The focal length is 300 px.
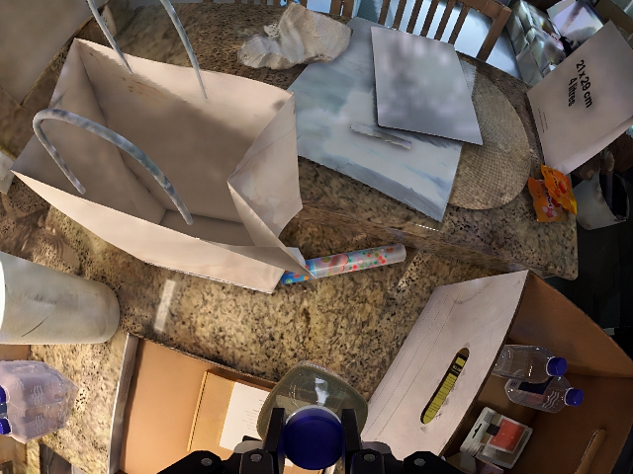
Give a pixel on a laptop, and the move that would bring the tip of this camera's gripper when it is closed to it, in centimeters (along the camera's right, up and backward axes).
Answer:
(426, 86), offset (21.1, 38.3, -36.0)

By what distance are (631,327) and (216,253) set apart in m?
1.439

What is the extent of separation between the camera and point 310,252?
20.87 inches

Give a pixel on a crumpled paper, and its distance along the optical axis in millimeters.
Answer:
(302, 36), 484 millimeters

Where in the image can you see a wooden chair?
(499, 18)

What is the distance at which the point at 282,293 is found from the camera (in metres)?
0.507

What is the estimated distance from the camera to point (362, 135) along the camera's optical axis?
1.510ft

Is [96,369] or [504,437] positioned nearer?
[504,437]

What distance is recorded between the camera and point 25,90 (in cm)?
35.6

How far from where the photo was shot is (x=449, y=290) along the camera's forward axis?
45.4 cm

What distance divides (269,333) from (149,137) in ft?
1.172

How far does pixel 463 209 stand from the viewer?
44.5 cm

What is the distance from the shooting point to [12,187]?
1.271 feet

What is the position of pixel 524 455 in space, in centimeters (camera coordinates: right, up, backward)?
(43.5, -45.8, -39.6)

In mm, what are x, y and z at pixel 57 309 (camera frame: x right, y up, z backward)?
(-365, -103, -301)

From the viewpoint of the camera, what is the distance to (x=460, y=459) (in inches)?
15.29

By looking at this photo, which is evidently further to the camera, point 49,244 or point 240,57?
point 49,244

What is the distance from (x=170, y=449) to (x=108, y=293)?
12.39 inches

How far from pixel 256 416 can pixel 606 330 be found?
1.908 metres

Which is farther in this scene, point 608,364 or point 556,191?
point 556,191
